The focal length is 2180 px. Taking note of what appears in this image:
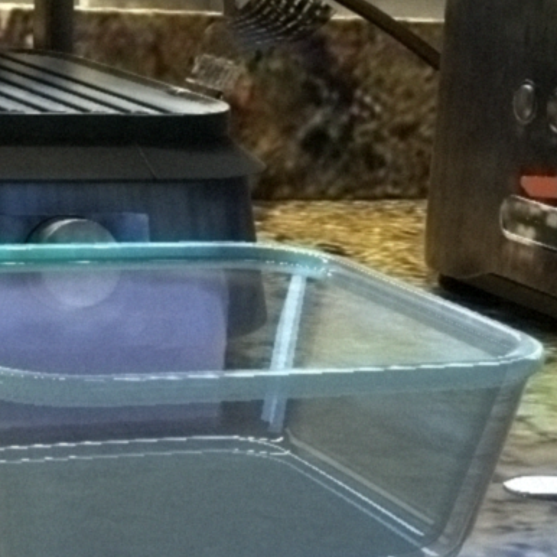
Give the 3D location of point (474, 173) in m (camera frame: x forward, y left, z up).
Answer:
(0.912, -0.081, 0.043)

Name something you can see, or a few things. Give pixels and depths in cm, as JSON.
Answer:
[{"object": "clear dish", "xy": [31, 416], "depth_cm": 50.0}]

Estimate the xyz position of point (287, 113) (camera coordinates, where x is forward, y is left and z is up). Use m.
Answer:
(1.166, -0.005, 0.088)

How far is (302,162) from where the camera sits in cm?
117.5

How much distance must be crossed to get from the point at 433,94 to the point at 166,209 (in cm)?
48.8

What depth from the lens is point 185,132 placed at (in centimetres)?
76.2

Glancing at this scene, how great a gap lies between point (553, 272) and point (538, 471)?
7.44 inches

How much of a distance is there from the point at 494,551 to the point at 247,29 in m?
0.444

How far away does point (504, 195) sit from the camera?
0.891 meters

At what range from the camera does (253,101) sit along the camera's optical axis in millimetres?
1156

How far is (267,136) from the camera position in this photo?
116.3cm

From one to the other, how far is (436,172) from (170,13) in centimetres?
24.1

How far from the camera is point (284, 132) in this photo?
1.167 meters

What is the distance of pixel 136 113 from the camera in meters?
0.763

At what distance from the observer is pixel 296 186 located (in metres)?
1.177
